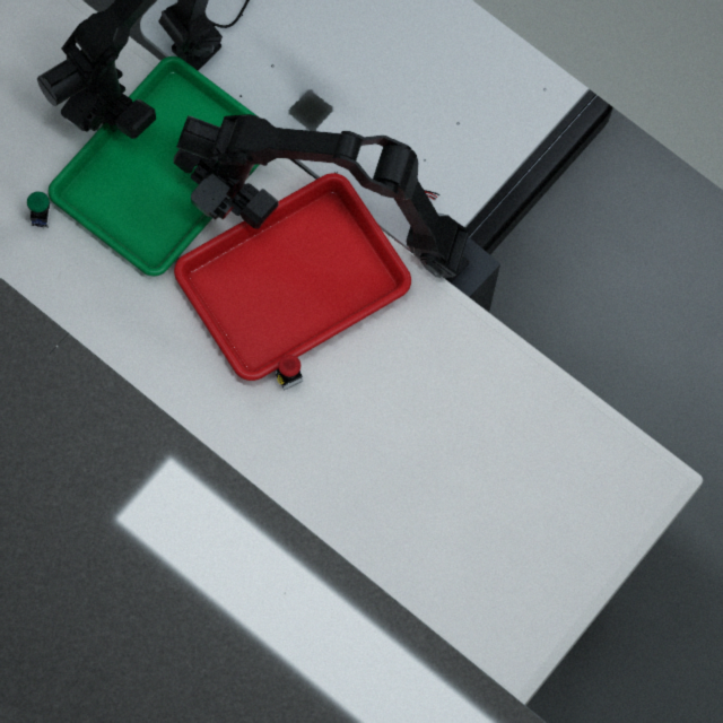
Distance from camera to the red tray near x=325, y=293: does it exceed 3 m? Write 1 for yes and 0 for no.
1
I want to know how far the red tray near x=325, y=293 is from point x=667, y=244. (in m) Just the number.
1.09
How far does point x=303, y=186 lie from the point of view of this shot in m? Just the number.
4.46
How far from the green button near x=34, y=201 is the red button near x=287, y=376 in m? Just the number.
0.52
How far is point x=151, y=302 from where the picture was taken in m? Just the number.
4.42
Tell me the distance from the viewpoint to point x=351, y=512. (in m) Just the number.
4.32
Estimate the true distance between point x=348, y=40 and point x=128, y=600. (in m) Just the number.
1.10
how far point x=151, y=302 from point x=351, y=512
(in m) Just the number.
0.50
